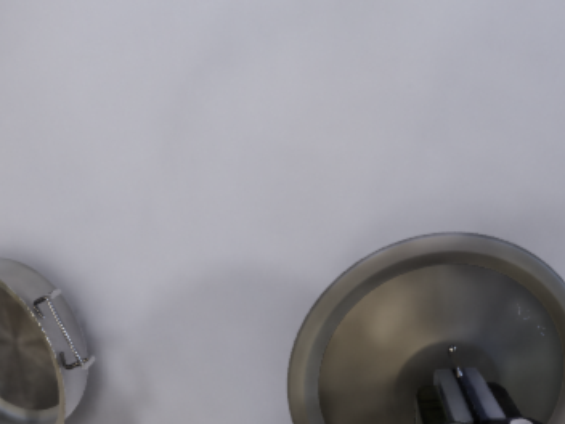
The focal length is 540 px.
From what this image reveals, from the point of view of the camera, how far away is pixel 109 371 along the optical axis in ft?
0.779

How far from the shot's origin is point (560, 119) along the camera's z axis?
0.647 feet

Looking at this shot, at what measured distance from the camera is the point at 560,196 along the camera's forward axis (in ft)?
0.660

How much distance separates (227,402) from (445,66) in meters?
0.172

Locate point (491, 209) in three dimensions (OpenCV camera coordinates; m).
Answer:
(0.084, -0.002, 0.206)

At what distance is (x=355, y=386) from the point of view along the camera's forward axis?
0.525 feet

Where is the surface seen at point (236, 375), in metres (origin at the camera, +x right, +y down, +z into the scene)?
(-0.021, 0.072, 0.229)

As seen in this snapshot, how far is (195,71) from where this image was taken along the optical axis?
0.702 feet

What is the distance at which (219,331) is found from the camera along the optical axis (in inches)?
8.95

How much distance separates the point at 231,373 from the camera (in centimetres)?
22.9

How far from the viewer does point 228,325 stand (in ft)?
0.743

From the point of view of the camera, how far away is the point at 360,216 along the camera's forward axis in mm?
213

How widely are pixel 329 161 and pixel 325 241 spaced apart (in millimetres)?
32

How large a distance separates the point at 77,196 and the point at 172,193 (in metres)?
0.045

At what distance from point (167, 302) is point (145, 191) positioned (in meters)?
0.049

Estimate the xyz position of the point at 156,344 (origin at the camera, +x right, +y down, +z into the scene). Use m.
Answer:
(-0.057, 0.059, 0.232)
